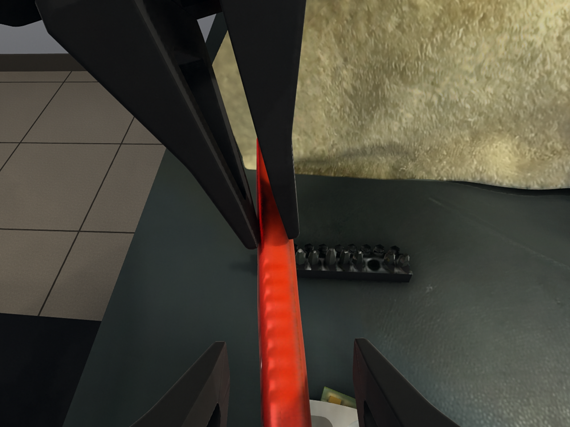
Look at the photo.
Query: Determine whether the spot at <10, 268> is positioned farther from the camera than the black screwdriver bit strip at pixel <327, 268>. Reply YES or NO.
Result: YES
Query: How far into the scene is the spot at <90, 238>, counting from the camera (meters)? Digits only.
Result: 1.175
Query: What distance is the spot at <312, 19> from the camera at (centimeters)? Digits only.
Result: 21.6
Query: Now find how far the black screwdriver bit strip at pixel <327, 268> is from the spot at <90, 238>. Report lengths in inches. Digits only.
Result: 44.8
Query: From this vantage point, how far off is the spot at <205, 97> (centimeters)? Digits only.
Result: 12.6
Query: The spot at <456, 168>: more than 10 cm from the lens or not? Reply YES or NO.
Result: YES
